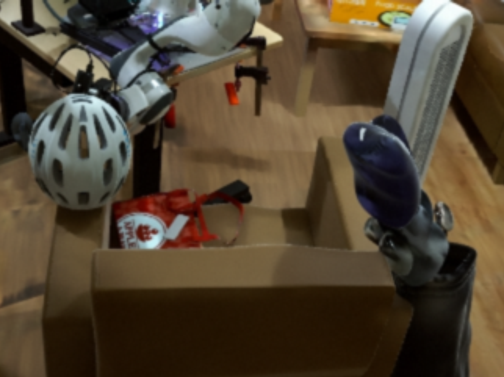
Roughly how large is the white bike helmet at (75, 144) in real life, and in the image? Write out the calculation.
True size ≈ 23.9 cm
Endpoints: (54, 101), (105, 203)
Size in pixels = √((105 - 54)² + (203 - 101)²) = 114 px
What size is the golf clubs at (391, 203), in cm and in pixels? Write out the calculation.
True size ≈ 35.5 cm
Endpoints: (359, 122), (424, 283)
Size in pixels = √((424 - 359)² + (283 - 122)²) = 174 px
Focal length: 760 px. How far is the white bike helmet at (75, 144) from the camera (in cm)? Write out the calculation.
Distance = focal length × true size / size in pixels = 760 × 23.9 / 114 = 159.3 cm
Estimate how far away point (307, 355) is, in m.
1.573
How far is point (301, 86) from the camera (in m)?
3.333
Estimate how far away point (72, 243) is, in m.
1.614
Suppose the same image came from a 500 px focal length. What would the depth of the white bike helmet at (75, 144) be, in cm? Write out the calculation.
Distance = focal length × true size / size in pixels = 500 × 23.9 / 114 = 104.8 cm
